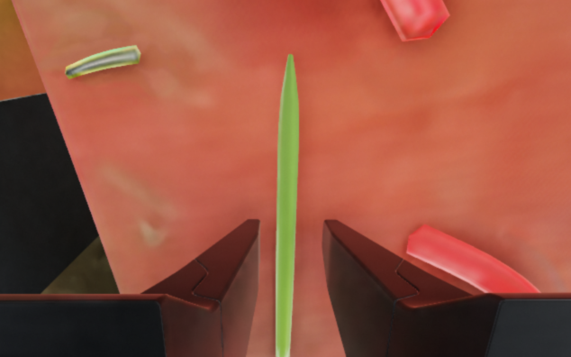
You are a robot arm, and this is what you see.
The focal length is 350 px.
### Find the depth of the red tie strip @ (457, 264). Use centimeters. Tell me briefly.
It's about 11.7 centimeters away.

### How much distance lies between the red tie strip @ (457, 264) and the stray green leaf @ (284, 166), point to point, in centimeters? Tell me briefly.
Roughly 6.7 centimeters.

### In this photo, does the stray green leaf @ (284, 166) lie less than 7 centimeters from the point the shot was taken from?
no

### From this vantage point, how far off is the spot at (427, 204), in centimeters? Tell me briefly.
It's about 11.4 centimeters away.

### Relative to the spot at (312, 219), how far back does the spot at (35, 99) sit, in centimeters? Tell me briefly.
It's 17.3 centimeters deeper.

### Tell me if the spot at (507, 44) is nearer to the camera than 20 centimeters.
yes

